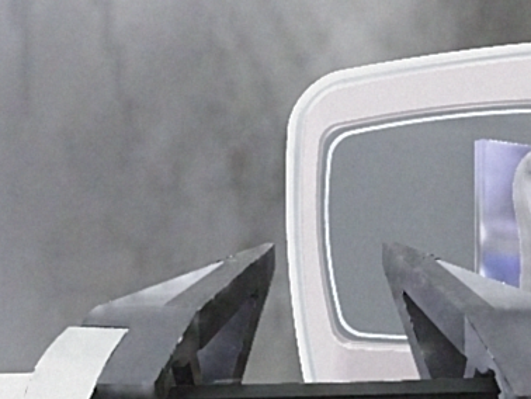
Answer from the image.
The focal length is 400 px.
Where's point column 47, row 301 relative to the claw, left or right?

For point column 47, row 301, it's left.

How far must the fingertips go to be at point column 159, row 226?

I estimate 11.9 centimeters.

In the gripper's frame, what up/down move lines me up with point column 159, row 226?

Shift 3.3 centimeters down.

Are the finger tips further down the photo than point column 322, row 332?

No.

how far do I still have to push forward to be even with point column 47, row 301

4.8 centimeters ahead.

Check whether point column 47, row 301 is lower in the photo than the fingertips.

Yes.

